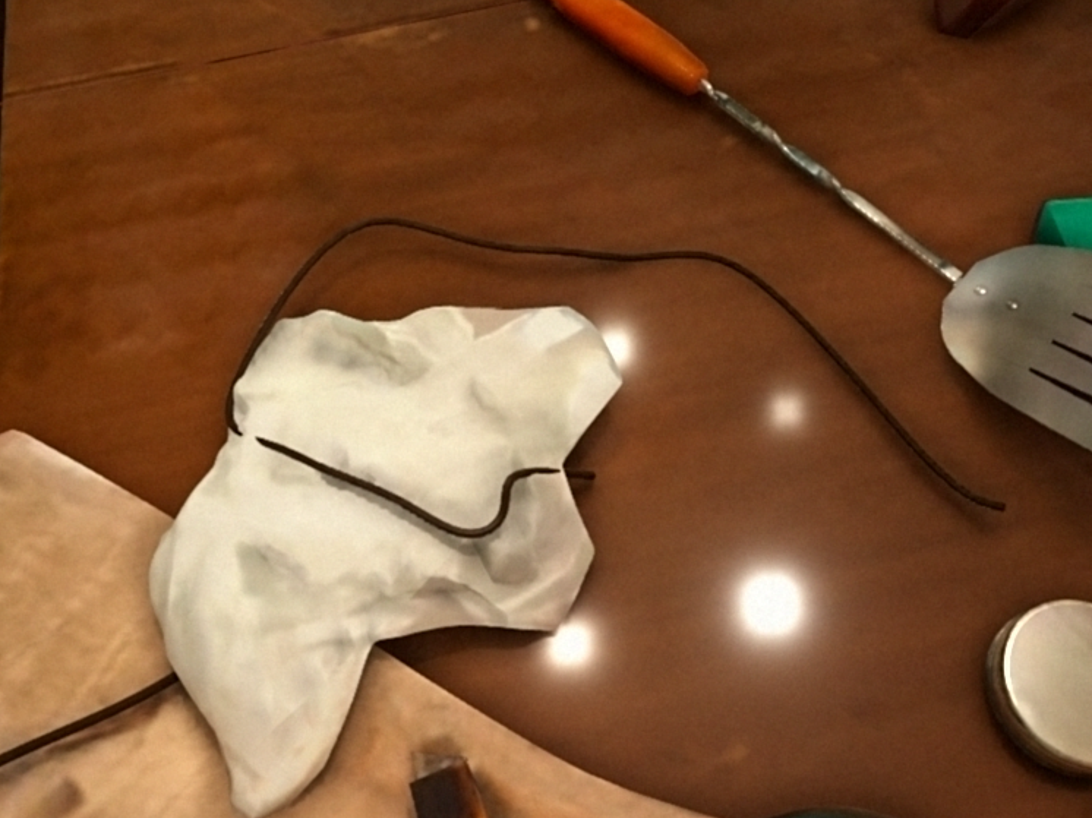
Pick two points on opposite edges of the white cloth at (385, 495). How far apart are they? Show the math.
Actual span ≈ 14.1 cm
Edge pixels: (164, 642), (608, 348)
Apparent span = √((608 - 164)² + (642 - 348)²) = 533 px
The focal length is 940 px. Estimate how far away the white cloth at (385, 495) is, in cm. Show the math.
Distance = focal length · actual span / apparent span = 940 · 14.1 / 533 = 24.9 cm
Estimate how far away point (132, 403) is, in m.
0.295
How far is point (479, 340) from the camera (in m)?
0.283
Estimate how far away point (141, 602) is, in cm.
26.1
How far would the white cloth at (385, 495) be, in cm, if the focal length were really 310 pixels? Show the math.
Distance = focal length · actual span / apparent span = 310 · 14.1 / 533 = 8.2 cm
